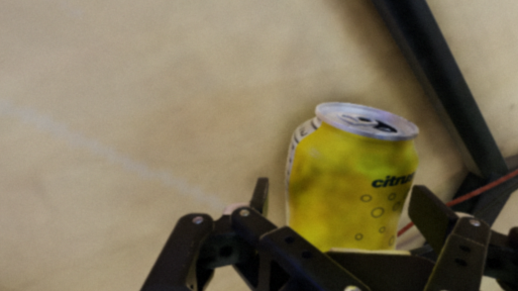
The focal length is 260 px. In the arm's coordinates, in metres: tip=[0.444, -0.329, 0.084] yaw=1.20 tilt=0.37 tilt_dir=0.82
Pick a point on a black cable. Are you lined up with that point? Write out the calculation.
Black cable: at (496, 199)
Spot straight below the gripper: (324, 170)
Error right in the picture ≈ 0.147 m
Error up in the picture ≈ -0.031 m
Picture right, in the arm's axes = (cos(yaw), sin(yaw)) = (cos(1.20), sin(1.20)) = (0.362, 0.932)
Picture up, in the arm's axes = (-sin(yaw), cos(yaw)) = (-0.932, 0.362)
Move = error right * picture right + error up * picture up = 0.147 * (0.362, 0.932) + (-0.031) * (-0.932, 0.362) = (0.082, 0.126) m
New position = tip + move = (0.444, -0.329) + (0.082, 0.126) = (0.526, -0.203) m
Length of the move = sqrt(0.082^2 + 0.126^2) = 0.150 m
Lined up (within 0.02 m)? 0.150 >= 0.02, so no
